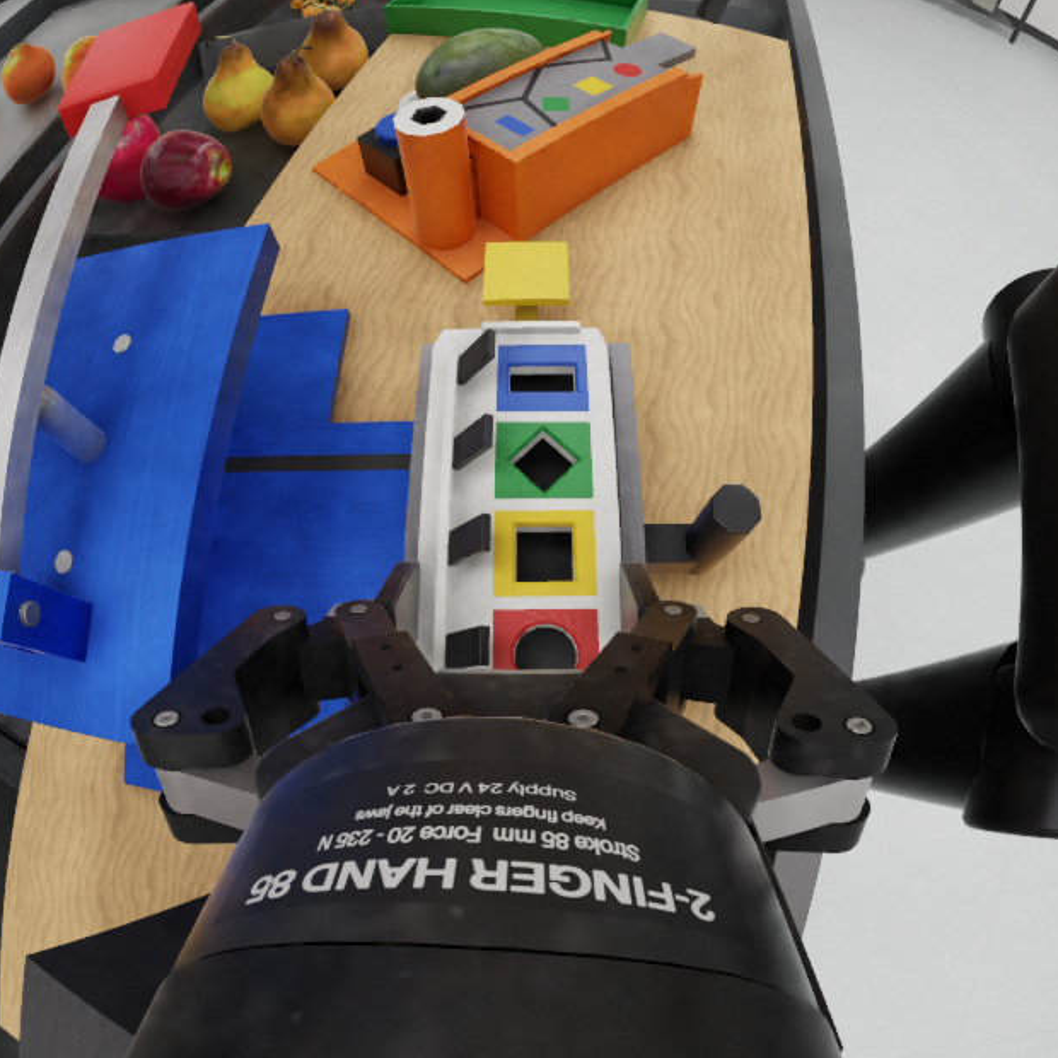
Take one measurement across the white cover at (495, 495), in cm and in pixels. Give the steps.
Physical span ≈ 6.4 cm
Opposite edges: (421, 495), (617, 495)
Span in pixels = 617 − 421 = 196 px
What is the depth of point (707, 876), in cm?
4.7
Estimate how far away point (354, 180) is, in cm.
35.2
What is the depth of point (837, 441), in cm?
31.2
